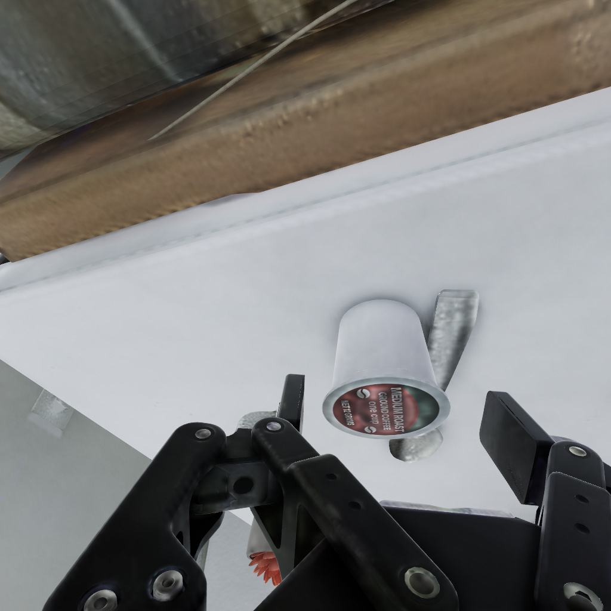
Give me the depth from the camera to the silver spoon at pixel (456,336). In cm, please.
18.4 centimetres
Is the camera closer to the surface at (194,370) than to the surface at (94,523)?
Yes
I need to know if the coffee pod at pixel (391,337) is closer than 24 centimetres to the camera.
Yes
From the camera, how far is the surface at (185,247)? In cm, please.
16.8 centimetres
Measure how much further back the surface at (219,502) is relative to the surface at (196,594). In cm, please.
4.4 centimetres
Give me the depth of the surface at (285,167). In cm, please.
17.6 centimetres
